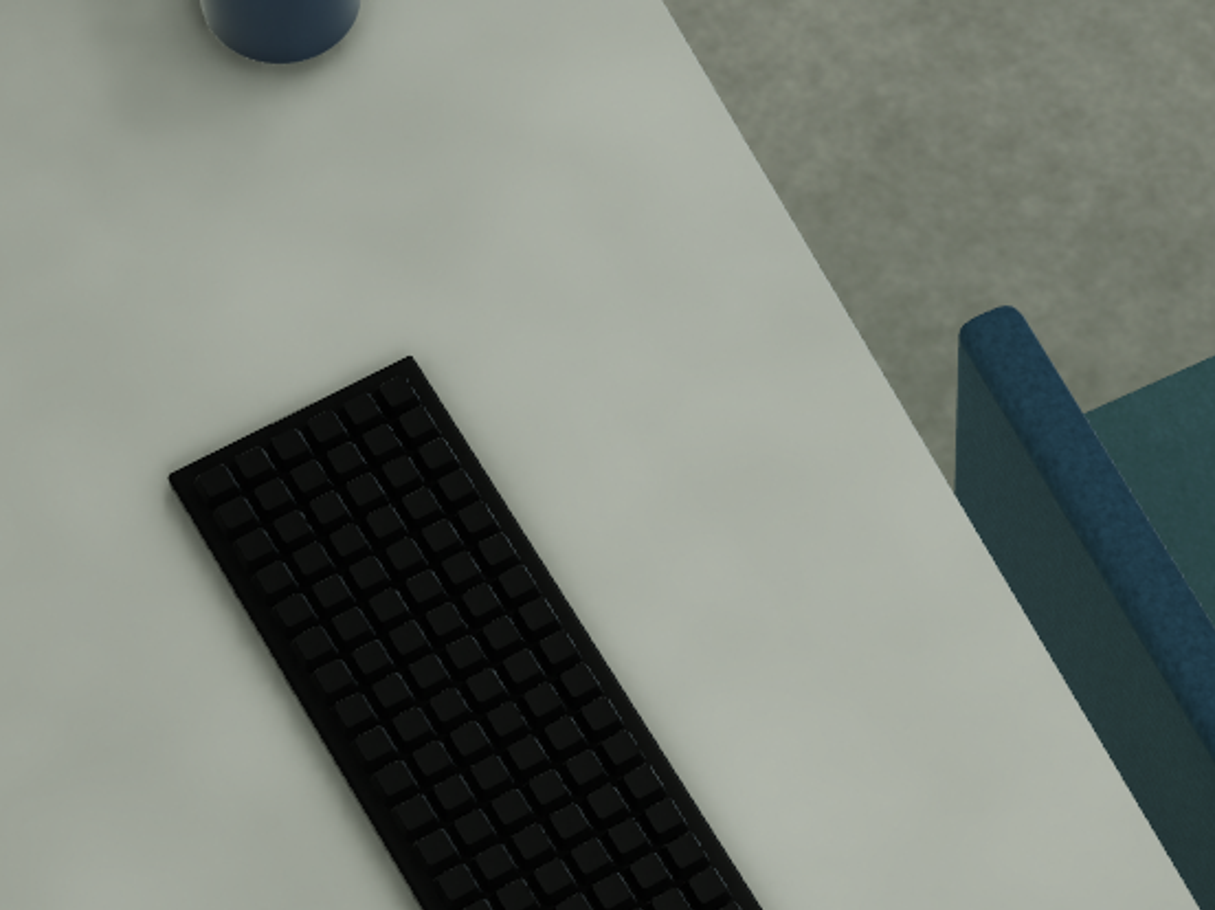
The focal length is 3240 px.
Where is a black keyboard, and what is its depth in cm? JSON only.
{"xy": [447, 645], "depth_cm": 148.1}
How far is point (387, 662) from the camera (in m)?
1.468
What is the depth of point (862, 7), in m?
2.515
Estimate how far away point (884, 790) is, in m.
1.477
